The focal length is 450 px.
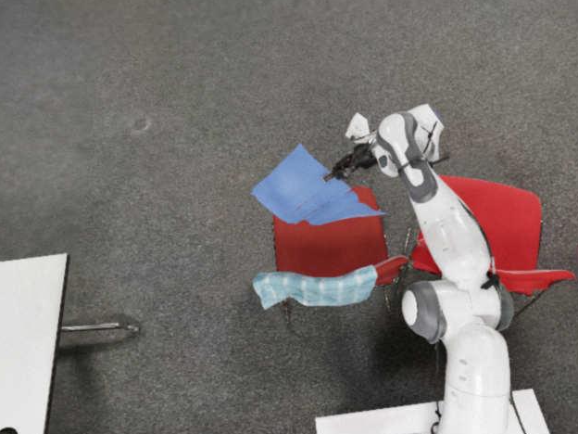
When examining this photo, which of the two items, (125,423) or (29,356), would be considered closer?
(29,356)

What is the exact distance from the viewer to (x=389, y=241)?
2.24 m

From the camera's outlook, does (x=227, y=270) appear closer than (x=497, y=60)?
Yes

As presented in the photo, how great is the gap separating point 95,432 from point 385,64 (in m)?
2.50

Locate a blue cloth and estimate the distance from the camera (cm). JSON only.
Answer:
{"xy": [301, 166], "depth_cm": 130.2}

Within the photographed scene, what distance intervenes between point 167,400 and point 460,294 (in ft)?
5.28

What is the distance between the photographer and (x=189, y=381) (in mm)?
2049

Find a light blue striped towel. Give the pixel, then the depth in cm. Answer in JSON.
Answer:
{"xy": [286, 287], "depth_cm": 142.5}

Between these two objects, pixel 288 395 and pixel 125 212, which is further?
pixel 125 212

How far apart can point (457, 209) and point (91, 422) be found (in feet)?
6.26

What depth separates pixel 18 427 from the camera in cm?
133.0

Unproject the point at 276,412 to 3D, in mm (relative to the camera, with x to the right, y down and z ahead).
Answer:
(-55, 850, 1954)

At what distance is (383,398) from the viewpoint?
193.3 centimetres

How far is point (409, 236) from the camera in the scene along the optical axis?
2244mm

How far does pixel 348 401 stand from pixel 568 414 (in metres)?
0.89

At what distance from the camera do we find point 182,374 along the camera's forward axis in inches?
81.36

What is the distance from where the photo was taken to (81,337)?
2195 millimetres

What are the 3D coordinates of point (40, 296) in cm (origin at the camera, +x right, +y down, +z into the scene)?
(-83.8, 26.7, 150.8)

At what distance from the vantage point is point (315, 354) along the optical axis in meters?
2.04
